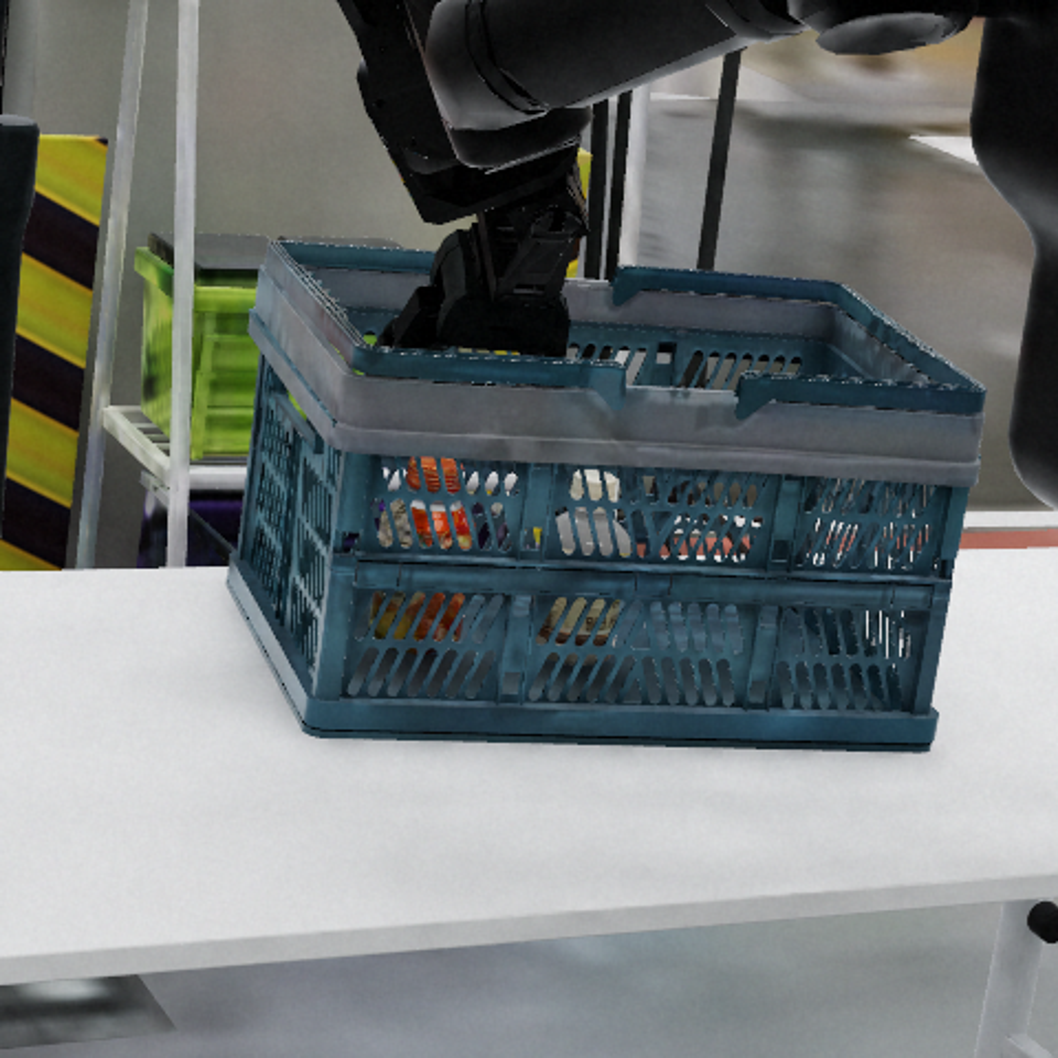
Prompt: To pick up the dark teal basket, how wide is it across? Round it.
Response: Around 0.5 meters.

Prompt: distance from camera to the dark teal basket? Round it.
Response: Around 2.5 meters.

